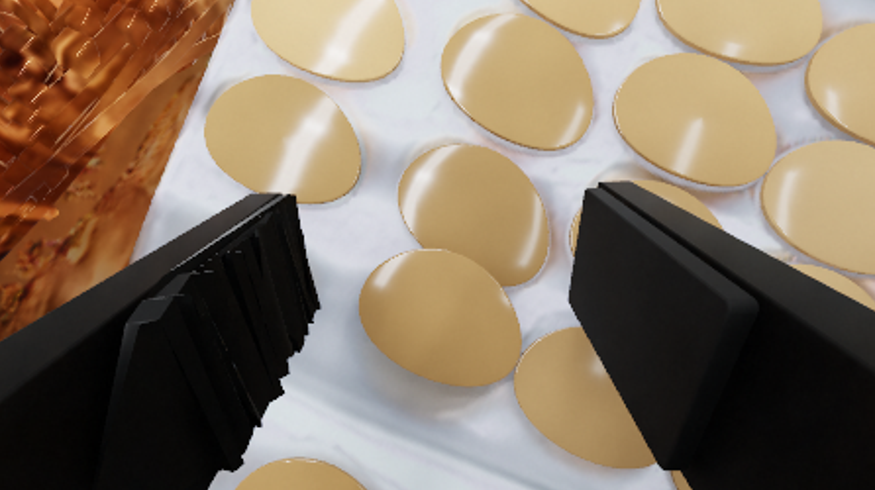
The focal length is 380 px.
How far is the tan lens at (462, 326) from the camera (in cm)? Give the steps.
Physical size: about 4.9 cm
Opposite edges: (367, 278), (519, 355)
Size in pixels = sqrt((519 - 367)^2 + (355 - 278)^2) = 170 px
Depth = focal length * physical size / size in pixels = 380 * 4.9 / 170 = 11.0 cm
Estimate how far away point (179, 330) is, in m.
0.043
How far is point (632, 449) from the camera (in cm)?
10.9
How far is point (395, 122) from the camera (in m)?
0.118
